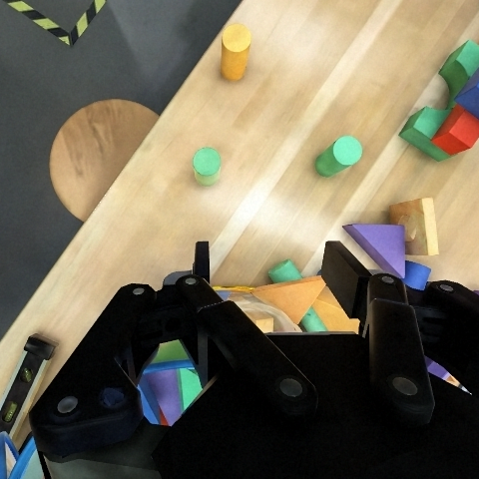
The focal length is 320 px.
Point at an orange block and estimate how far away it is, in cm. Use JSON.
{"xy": [418, 206], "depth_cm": 42.1}
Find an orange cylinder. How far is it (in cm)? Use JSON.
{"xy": [234, 50], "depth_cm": 41.7}
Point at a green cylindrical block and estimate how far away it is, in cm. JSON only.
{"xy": [288, 268], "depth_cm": 44.8}
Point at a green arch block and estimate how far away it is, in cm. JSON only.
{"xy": [457, 62], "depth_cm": 45.9}
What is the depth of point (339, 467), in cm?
6.1
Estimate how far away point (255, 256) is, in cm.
48.5
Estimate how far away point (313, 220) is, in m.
0.49
